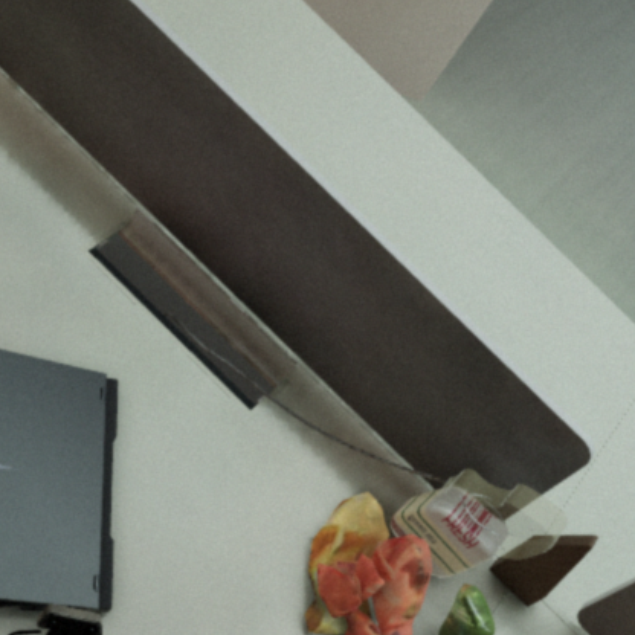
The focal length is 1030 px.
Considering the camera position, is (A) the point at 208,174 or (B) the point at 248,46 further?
(B) the point at 248,46

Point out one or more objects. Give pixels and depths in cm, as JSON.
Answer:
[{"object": "white printed package", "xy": [461, 524], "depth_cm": 151.7}]

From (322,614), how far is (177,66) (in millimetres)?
828

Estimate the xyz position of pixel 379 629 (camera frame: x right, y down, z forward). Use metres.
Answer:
(0.090, 0.456, 1.470)

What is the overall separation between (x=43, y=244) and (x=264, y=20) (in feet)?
2.60

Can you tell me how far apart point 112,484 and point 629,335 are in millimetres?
1183

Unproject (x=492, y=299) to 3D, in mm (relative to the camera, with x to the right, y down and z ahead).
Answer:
(346, -35, 2020)

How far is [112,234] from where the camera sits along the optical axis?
1.72m

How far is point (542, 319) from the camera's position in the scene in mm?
2053

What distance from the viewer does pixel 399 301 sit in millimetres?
1516

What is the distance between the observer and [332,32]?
224.8 cm

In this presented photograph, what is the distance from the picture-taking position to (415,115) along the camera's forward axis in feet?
7.29

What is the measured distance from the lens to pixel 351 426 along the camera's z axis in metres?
1.71

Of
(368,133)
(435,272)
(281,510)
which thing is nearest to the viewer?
(281,510)

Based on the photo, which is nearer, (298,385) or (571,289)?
(298,385)

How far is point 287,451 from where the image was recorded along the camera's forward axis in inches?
64.24

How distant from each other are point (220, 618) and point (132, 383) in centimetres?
38.3

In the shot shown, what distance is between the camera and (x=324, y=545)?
5.075 feet
